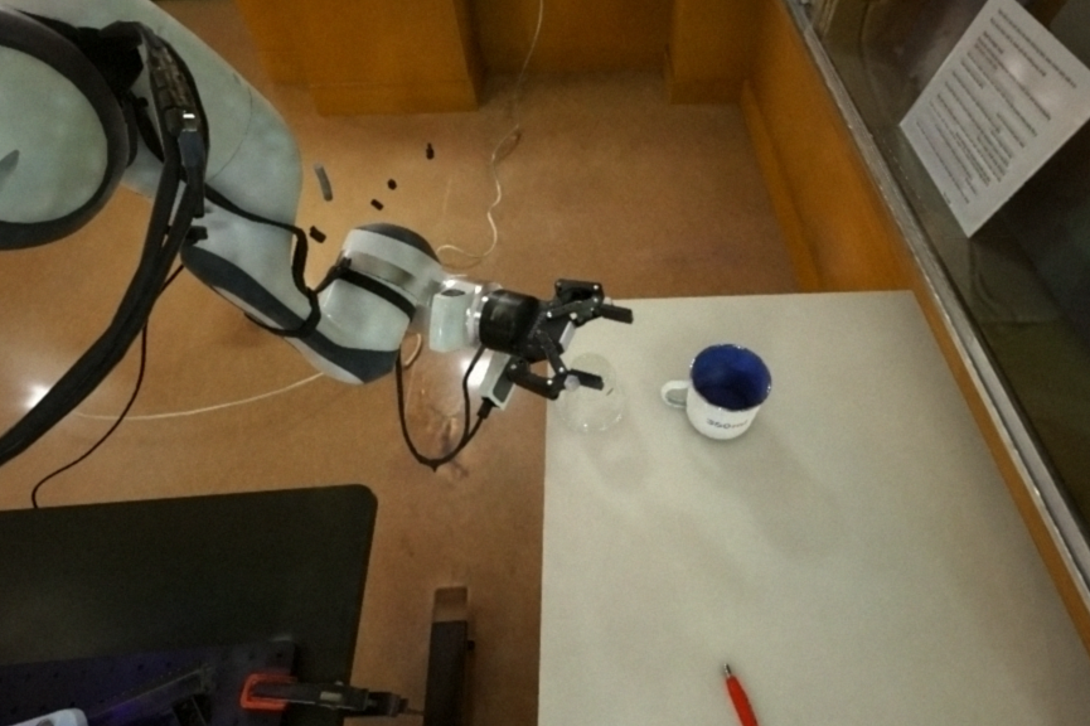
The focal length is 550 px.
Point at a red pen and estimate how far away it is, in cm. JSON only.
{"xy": [740, 702], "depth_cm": 53.9}
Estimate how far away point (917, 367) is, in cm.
77.4
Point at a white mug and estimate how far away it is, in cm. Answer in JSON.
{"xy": [732, 371], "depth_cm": 73.3}
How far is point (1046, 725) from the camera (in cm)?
53.4
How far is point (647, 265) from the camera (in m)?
1.969
